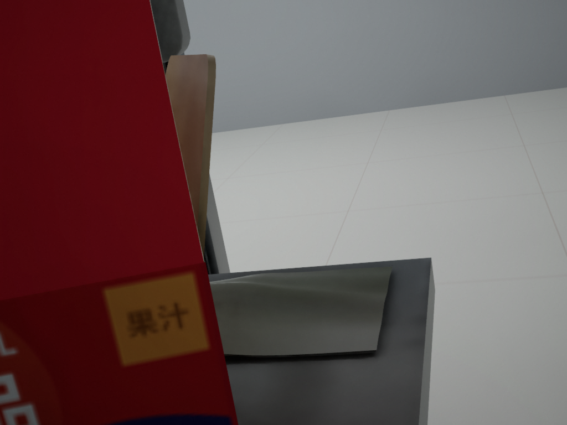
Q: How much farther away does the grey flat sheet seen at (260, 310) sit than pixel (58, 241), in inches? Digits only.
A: 9.6
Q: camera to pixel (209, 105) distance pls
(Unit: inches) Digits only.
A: 8.6
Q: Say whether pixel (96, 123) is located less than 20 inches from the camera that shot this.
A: Yep
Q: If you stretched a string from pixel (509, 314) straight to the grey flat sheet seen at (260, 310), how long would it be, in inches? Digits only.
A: 66.0
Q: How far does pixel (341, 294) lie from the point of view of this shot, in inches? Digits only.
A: 18.0
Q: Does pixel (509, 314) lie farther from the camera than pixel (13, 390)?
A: Yep
